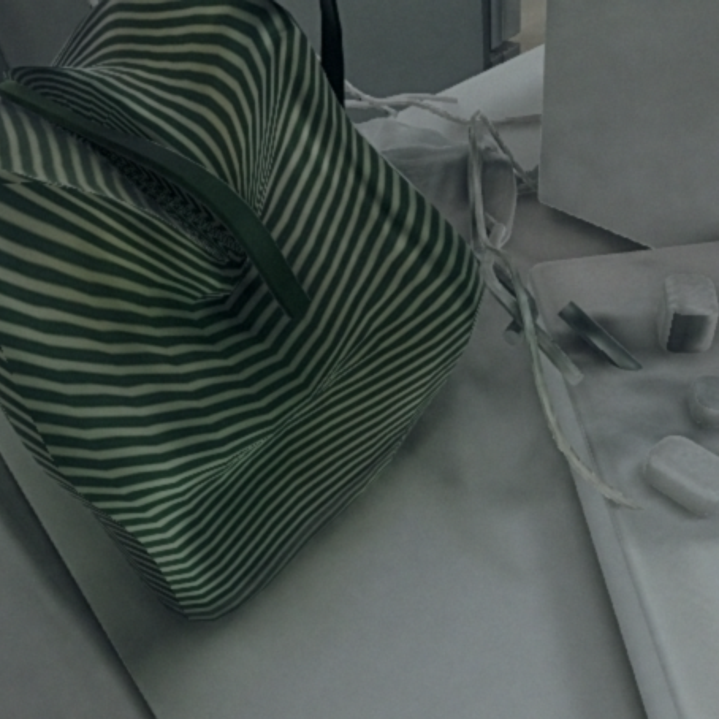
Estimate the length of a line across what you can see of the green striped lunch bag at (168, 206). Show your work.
Real size ≈ 25.6 cm
Edge pixels: (71, 34), (342, 511)
Apparent size = √((342 − 71)² + (511 − 34)²) = 549 px
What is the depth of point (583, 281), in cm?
36.1
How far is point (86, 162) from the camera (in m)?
0.263
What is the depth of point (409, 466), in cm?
33.7
